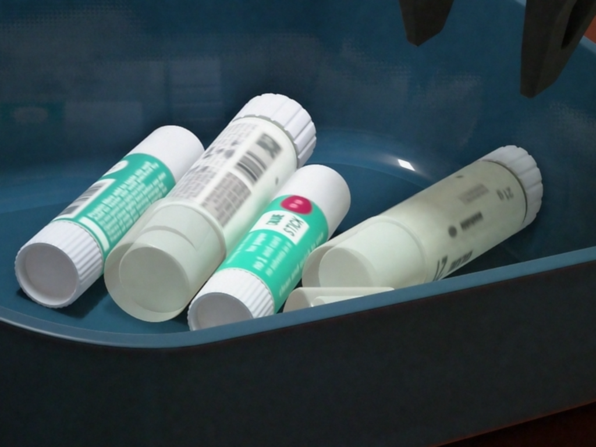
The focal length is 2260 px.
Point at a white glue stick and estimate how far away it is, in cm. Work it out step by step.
Position in the image: (458, 231)
Endpoints: (449, 175), (489, 249)
Apparent size = sqrt((489 - 449)**2 + (249 - 175)**2) = 84 px
Physical size ~ 2.3 cm
Distance = focal length * physical size / apparent size = 2260 * 2.3 / 84 = 61.9 cm
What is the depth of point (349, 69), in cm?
67.2
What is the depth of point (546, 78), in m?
0.587
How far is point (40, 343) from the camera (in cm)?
46.0
